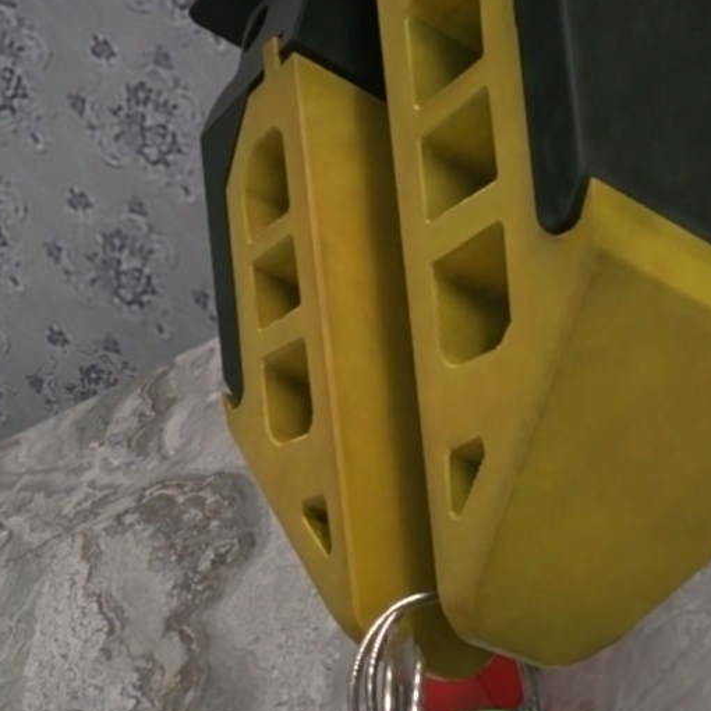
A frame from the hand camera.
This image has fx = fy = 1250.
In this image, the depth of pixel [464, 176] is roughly 4in.
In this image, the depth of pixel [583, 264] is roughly 4in.
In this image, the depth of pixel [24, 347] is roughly 30in.
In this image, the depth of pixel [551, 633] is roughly 4in.
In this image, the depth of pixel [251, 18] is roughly 6in.
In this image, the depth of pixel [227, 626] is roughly 17in.
